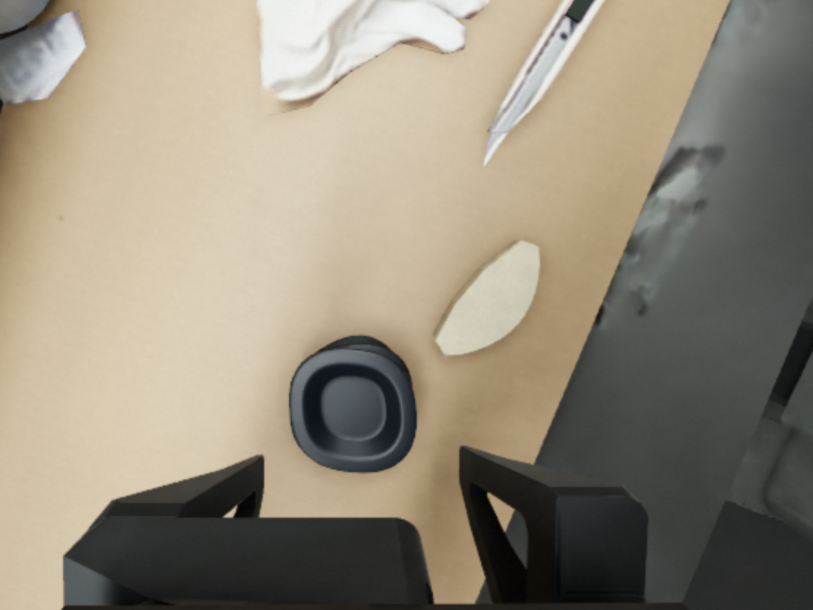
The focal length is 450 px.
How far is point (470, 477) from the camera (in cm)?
15.6
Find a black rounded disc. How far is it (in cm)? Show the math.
Position in the image: (370, 390)
Edges: (289, 410), (416, 410)
Span in the image = 416 - 289 = 127 px
Actual span ~ 6.2 cm
Depth = focal length * actual span / span in the image = 450 * 6.2 / 127 = 22.0 cm
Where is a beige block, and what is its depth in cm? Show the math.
Position in the image: (496, 285)
Edges: (441, 351), (539, 253)
Span in the image = sqrt((539 - 441)**2 + (351 - 253)**2) = 139 px
Actual span ~ 6.9 cm
Depth = focal length * actual span / span in the image = 450 * 6.9 / 139 = 22.3 cm
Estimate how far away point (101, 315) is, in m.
0.240
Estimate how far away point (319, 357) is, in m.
0.219
